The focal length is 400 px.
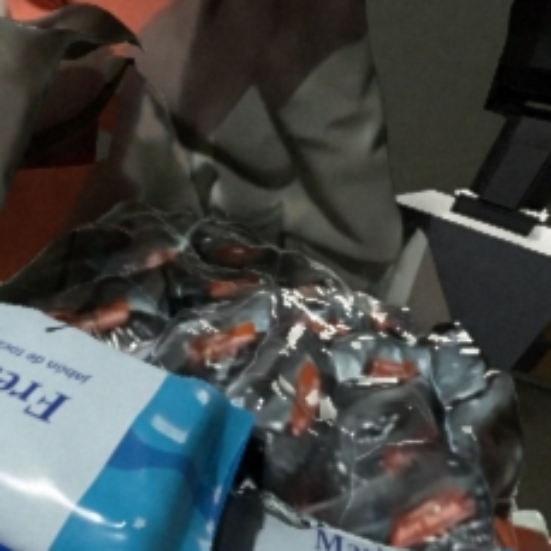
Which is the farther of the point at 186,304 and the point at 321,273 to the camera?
the point at 321,273

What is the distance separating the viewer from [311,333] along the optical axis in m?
0.196

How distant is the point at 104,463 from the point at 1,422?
25 mm

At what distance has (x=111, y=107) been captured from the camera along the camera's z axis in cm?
31.2

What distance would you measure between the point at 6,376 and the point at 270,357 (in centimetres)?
9.8

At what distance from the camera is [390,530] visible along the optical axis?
12.7 cm

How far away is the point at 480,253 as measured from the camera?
12.93 inches

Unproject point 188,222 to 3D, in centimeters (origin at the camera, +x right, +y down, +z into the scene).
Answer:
(-6.2, -3.0, 27.5)

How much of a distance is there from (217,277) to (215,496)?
0.147 meters

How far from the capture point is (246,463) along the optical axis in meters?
0.119

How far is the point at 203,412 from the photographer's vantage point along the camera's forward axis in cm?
9.4

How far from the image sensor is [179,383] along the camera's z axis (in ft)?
0.328

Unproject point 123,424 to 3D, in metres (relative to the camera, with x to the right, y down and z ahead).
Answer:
(-0.035, 0.035, 0.082)

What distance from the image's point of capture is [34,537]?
0.060 metres

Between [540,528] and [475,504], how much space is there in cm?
5.4
